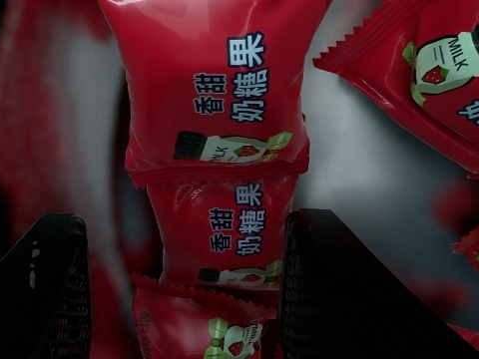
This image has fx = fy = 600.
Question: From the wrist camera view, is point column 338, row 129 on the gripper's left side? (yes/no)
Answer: No

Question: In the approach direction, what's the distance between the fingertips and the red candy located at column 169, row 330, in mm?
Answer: 13

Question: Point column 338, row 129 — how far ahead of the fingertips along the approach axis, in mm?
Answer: 25

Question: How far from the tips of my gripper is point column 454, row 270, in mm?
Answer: 64

